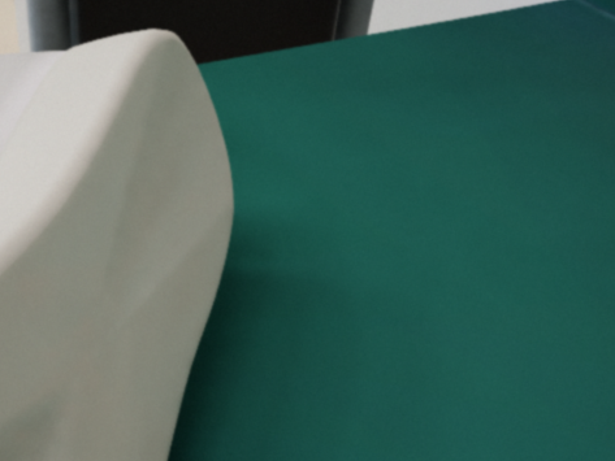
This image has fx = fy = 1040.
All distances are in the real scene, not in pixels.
I want to know how far the point at [483, 179] is from the point at [94, 404]. Reply in plain English.
=> About 22.0 cm apart.
Give an estimate of the distance between the point at [512, 333] and the point at [73, 385]. Reply in plain English.
=> roughly 15.8 cm
Guess how far the point at [570, 135] is from the lens. Reply in plain English.
=> That's 43.3 cm.
